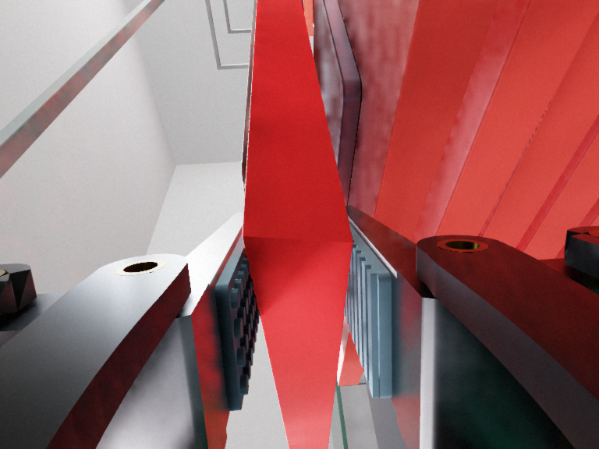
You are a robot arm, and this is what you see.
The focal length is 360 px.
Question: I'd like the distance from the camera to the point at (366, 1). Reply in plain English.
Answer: 6.3 in from the camera.

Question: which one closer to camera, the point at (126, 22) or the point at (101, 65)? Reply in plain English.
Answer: Should be the point at (101, 65).

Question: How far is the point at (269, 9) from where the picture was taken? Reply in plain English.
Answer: Roughly 6.4 in.

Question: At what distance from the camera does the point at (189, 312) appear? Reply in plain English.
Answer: Maybe 1.7 in.

